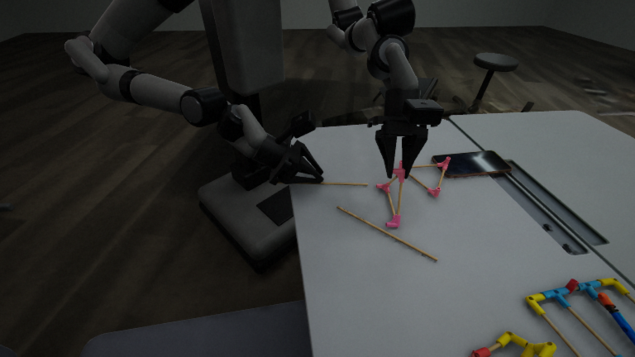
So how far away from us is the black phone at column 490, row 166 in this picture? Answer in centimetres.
59.8
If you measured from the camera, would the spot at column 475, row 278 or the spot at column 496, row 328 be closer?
spot at column 496, row 328
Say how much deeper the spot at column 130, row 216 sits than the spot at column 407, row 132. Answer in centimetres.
84.9
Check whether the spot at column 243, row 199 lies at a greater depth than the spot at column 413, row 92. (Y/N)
Y
